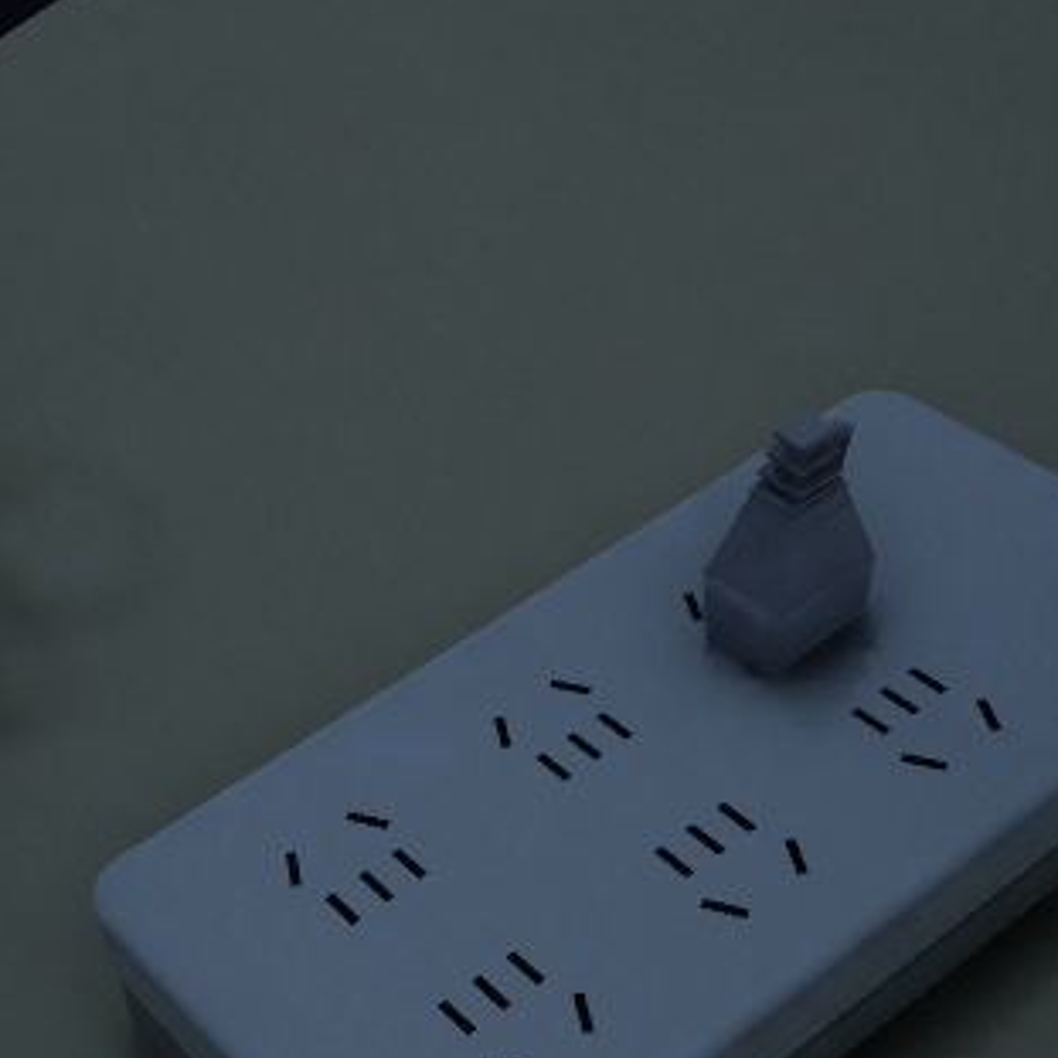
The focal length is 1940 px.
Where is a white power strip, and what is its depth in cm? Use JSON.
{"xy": [648, 831], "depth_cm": 28.9}
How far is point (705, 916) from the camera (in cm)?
27.7
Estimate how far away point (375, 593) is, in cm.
37.9
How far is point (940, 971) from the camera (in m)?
0.297
